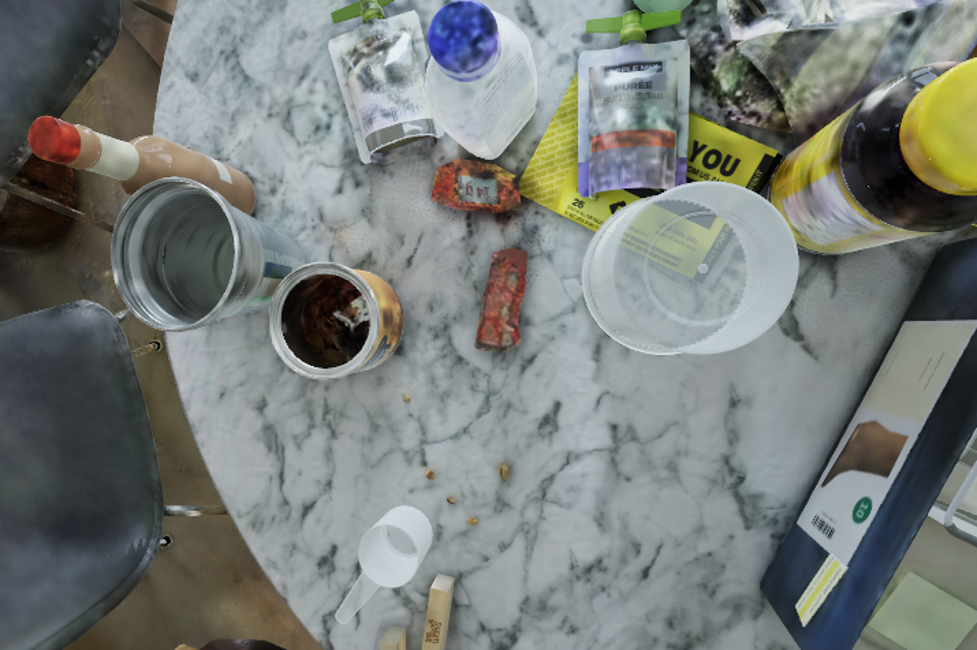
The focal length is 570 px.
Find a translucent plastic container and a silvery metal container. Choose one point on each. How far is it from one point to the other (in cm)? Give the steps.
Translucent plastic container: at (728, 291), depth ≈ 28.1 cm
Silvery metal container: at (239, 269), depth ≈ 36.0 cm
Gap in the image plane ≈ 27.1 cm
Depth gap = 36.0 − 28.1 = 7.9 cm
Distance = √(gap in the image plane² + depth gap²) = √(27.1² + 7.9²) = 28.2 cm
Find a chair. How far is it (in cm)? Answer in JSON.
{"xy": [18, 497], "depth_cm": 93.2}
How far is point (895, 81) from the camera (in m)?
0.271
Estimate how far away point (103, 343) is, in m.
0.862
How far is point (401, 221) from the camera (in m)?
0.459
